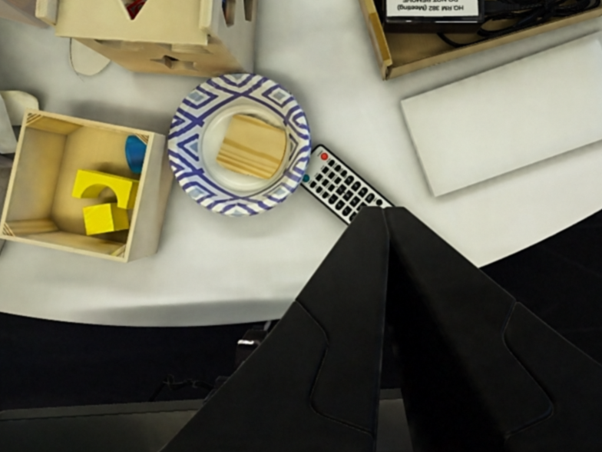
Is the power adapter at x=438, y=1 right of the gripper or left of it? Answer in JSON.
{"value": "right"}
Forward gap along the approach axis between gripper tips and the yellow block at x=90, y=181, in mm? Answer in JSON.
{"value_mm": 308}
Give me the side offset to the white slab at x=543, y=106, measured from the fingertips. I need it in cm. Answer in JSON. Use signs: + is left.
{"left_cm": -21.1}
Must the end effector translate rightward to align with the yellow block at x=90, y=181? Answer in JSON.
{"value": false}
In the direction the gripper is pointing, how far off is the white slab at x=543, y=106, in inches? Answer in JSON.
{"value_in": 14.4}
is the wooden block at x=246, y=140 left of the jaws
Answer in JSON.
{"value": true}
